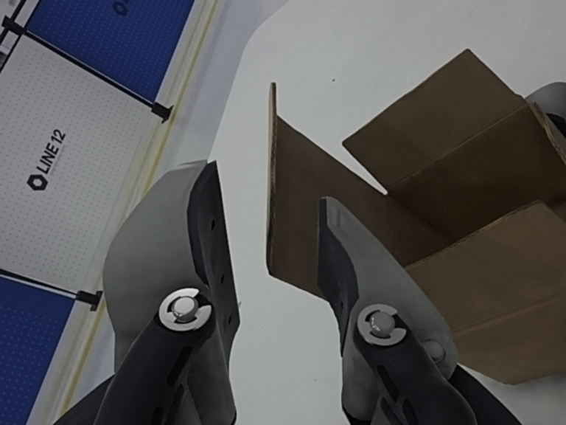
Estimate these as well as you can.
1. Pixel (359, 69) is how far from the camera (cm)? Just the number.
45.1
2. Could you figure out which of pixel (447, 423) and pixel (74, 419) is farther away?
pixel (74, 419)
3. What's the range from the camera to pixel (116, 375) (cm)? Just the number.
6.9
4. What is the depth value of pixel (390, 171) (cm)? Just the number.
21.9
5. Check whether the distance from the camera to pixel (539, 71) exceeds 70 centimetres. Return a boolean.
false
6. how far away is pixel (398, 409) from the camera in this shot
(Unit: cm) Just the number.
7.1
